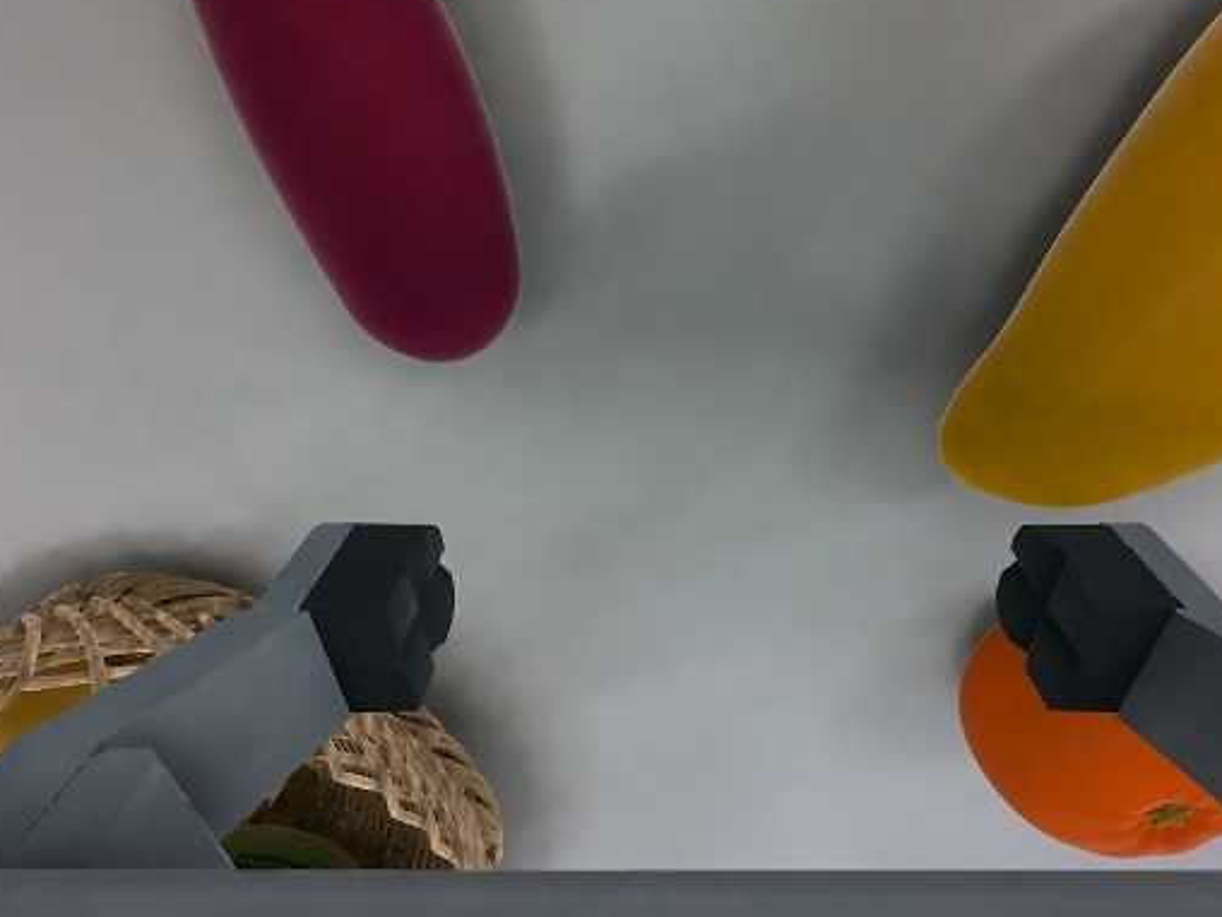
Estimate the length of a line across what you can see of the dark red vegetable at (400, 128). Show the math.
True size ~ 4.1 cm
Opposite edges: (272, 184), (481, 94)
Size in pixels = sqrt((481 - 272)**2 + (184 - 94)**2) = 228 px
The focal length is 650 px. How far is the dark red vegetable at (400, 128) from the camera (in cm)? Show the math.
Depth = focal length * true size / size in pixels = 650 * 4.1 / 228 = 11.7 cm
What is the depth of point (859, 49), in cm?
13.4
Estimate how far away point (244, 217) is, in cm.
15.5
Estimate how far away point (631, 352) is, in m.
0.169
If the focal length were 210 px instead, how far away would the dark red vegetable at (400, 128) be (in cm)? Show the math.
Depth = focal length * true size / size in pixels = 210 * 4.1 / 228 = 3.8 cm
